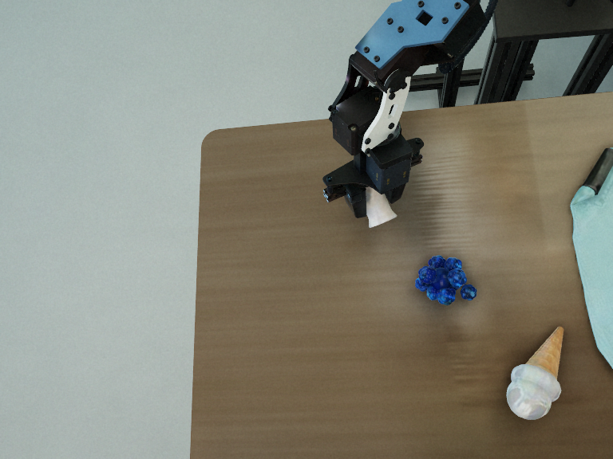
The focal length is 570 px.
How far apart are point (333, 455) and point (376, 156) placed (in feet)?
0.942

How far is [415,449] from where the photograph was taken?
0.527 metres

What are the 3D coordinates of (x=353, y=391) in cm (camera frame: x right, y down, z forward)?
(4.6, 15.8, 55.1)

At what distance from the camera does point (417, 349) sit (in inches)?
21.81

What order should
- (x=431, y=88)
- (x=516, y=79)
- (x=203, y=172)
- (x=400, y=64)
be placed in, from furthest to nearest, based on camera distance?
(x=431, y=88) > (x=516, y=79) > (x=203, y=172) > (x=400, y=64)

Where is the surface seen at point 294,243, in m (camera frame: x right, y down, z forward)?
(-0.012, 0.015, 0.605)

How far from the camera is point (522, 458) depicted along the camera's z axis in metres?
0.512

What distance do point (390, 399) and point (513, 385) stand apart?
4.49 inches

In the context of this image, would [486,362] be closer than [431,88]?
Yes

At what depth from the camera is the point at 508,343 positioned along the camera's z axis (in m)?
0.543

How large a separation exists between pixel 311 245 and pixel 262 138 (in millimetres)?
141

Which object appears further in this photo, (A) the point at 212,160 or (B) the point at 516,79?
(B) the point at 516,79

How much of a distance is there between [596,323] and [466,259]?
0.433ft

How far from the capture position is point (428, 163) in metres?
0.610

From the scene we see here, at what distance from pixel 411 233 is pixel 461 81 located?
3.014 feet

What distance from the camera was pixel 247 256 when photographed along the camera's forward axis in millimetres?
608

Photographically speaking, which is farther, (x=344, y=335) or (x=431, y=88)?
(x=431, y=88)

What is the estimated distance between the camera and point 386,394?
546 millimetres

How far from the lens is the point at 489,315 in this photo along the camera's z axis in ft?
1.815

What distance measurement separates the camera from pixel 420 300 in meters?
0.568

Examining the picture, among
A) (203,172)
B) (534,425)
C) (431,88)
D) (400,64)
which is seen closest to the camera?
(400,64)

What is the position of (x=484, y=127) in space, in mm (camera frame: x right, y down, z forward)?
(193, -111, 613)

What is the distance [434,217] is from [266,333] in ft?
0.695
